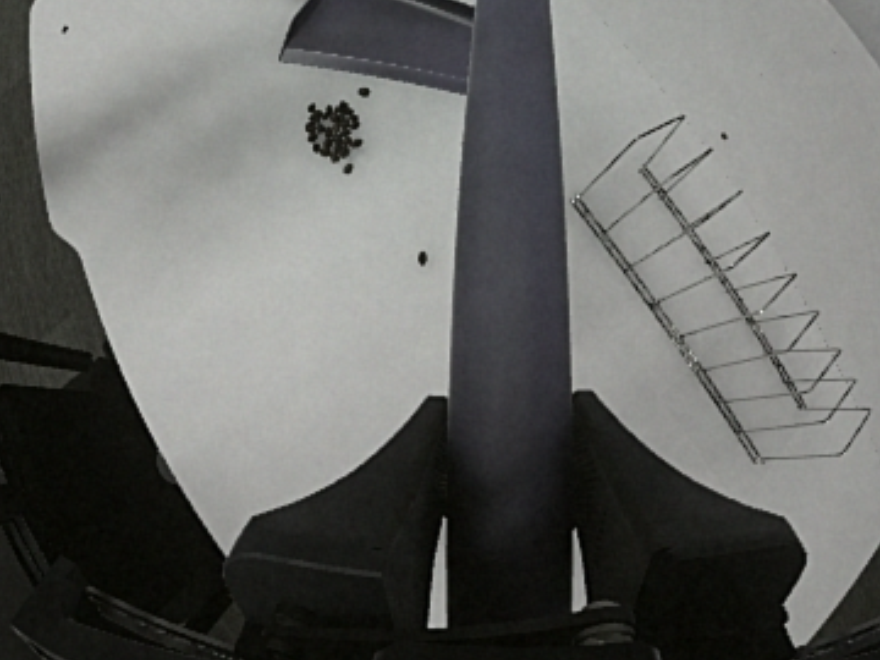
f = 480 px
Question: Do you know how far the fingertips are from the purple grey dustpan at (x=348, y=33)? I need it in mm. Tell me briefly.
Answer: From the end effector fingertips to the purple grey dustpan at (x=348, y=33) it is 413 millimeters.

